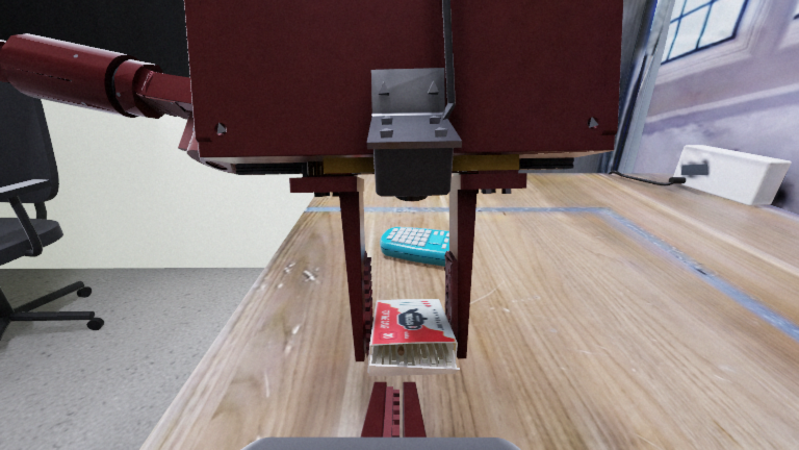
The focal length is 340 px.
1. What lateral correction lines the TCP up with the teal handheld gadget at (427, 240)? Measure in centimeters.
right 3.3 cm
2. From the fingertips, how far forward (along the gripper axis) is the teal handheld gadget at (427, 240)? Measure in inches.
about 11.2 in
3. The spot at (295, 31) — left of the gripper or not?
yep
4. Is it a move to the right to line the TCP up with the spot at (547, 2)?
yep
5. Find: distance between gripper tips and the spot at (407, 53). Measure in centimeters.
about 12.4 cm
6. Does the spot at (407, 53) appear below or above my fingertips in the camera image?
above
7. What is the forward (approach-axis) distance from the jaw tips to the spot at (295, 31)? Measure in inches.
about 1.2 in
